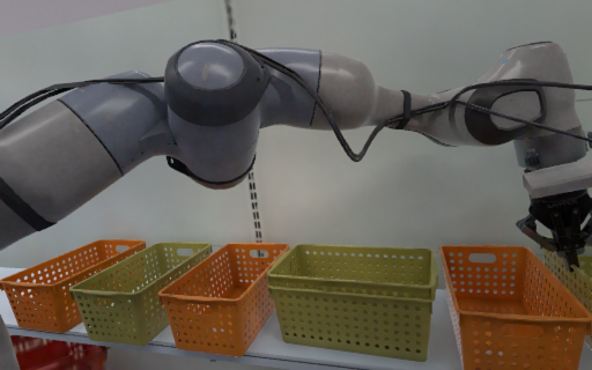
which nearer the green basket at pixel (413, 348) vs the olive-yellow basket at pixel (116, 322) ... the green basket
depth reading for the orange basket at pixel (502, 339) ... 505 millimeters
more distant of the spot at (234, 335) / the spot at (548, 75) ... the spot at (234, 335)
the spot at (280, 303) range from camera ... 647 millimeters
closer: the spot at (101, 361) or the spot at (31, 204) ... the spot at (31, 204)
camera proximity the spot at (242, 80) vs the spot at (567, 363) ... the spot at (242, 80)
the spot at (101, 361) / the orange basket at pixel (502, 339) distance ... 1108 millimeters
